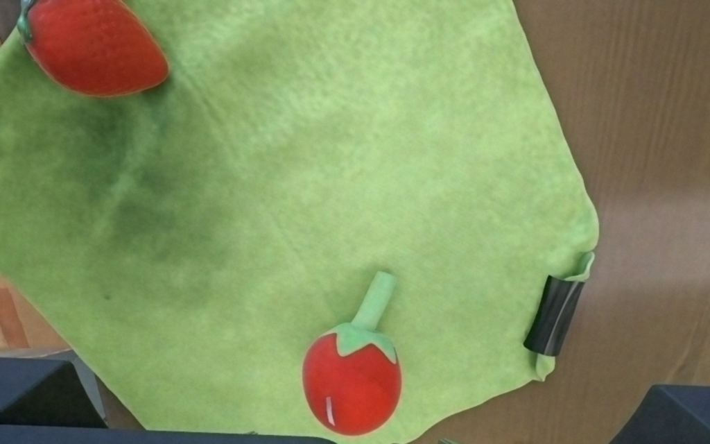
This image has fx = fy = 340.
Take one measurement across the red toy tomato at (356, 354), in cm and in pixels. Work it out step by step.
True size ≈ 4.6 cm
Edge pixels: (304, 357), (396, 352)
Size in pixels = √((396 - 304)² + (357 - 352)²) = 92 px
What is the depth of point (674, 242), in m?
0.185
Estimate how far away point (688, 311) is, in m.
0.197
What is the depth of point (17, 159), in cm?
16.1
